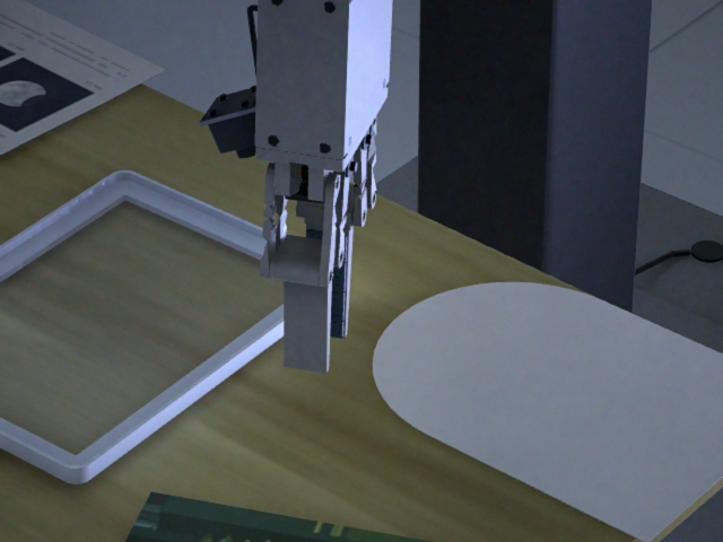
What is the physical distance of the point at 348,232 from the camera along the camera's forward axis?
4.353ft

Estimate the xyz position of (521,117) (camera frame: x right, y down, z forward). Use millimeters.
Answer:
(111, -106, 2002)

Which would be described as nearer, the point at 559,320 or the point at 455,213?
the point at 559,320

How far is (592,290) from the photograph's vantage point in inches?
83.53

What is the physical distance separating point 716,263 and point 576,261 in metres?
0.270

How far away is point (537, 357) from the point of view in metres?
1.497

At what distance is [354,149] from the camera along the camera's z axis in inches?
49.76

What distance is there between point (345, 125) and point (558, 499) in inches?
10.18

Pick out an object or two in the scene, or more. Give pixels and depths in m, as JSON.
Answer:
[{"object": "white arched board", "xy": [520, 365], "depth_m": 1.491}]

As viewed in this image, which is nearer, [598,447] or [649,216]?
[598,447]

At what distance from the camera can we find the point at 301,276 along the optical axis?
1275 millimetres

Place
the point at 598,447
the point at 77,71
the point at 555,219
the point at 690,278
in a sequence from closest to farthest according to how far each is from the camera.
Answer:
the point at 598,447 < the point at 77,71 < the point at 555,219 < the point at 690,278

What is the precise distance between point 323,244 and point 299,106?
0.066 metres

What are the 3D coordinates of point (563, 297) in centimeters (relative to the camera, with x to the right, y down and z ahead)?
(10.7, 1.4, 154.1)

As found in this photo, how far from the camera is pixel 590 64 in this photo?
1996mm

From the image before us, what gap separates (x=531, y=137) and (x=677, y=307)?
1.005 ft

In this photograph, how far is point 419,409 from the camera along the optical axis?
57.49 inches

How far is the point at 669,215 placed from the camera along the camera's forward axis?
2379 mm
